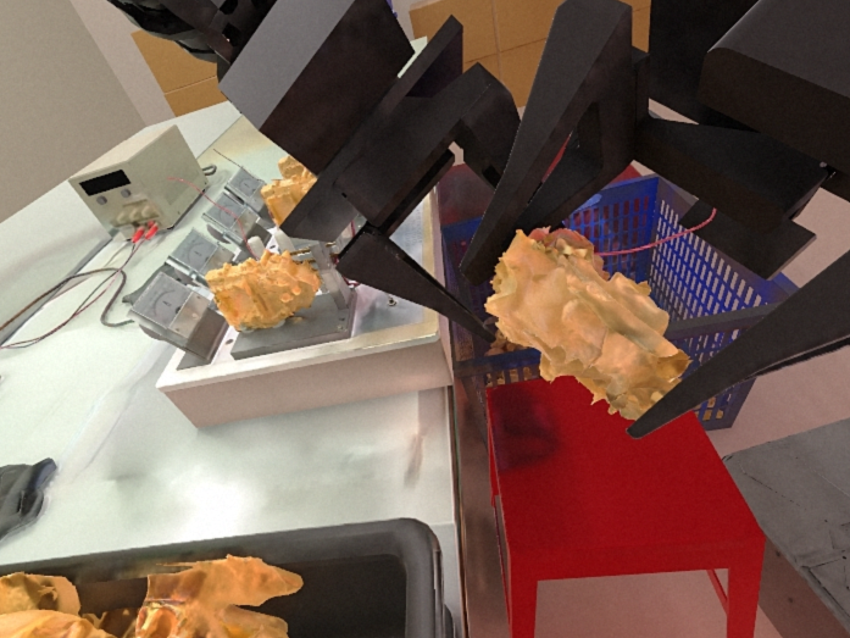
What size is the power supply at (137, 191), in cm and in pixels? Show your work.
Physical size ~ 27.8 cm
Opposite edges: (97, 218), (192, 155)
Apparent size = sqrt((192 - 97)**2 + (218 - 155)**2) = 114 px
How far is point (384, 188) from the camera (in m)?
0.176
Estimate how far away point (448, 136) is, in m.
0.172
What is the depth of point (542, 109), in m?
0.121
